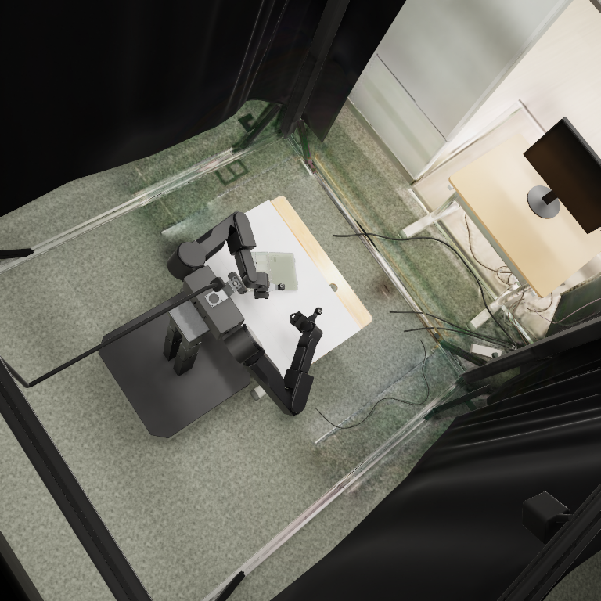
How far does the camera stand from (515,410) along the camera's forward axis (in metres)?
2.820

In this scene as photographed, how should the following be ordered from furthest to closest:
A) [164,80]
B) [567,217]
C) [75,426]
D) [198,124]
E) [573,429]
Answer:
[198,124] → [567,217] → [75,426] → [164,80] → [573,429]

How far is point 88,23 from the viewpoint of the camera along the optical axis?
2172 mm

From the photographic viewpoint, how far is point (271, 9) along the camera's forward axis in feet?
9.360

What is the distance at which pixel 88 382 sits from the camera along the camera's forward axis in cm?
307.8

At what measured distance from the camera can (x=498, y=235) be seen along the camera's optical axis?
3.069m

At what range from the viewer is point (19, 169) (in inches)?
109.01

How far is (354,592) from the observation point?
2.118m

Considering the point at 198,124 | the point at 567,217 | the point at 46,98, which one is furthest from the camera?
the point at 198,124

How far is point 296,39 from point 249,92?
1.649 ft

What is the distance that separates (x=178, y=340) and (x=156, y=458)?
0.763 meters

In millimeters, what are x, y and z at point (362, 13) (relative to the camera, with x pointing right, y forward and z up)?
(304, 2869, 1401)

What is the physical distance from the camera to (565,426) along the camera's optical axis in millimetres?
2159

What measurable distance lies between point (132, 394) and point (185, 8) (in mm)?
1761

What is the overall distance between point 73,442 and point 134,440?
29.8cm

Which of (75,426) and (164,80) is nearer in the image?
(164,80)

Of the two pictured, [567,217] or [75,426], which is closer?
[75,426]

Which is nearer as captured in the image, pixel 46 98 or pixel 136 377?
pixel 46 98

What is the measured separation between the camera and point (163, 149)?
3477 millimetres

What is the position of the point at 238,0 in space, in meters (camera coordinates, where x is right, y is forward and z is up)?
(-0.276, 2.608, 1.333)

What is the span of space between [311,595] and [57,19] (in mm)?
2461

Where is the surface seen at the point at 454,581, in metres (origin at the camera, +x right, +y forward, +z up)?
(0.418, 1.595, -0.762)

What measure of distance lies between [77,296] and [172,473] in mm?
1088
